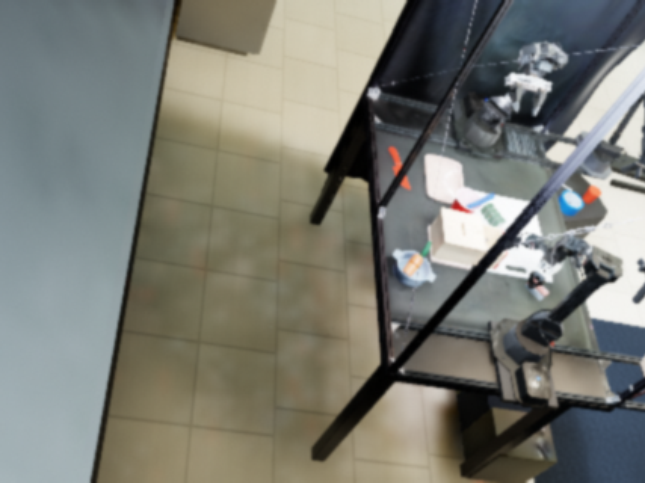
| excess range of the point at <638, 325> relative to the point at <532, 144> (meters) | 0.68 |
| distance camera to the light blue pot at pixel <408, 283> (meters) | 2.35 |
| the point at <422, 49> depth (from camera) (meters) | 2.73 |
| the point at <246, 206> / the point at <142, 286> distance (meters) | 0.66 |
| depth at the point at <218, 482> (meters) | 2.59 |
